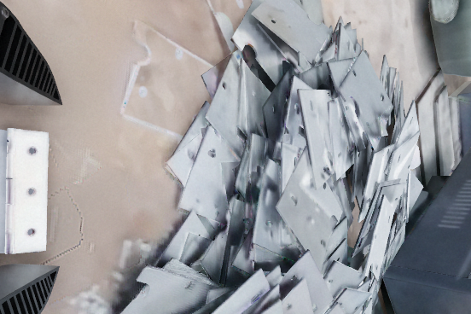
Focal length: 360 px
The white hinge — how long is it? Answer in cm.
5.8 cm
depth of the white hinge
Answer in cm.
16.9 cm
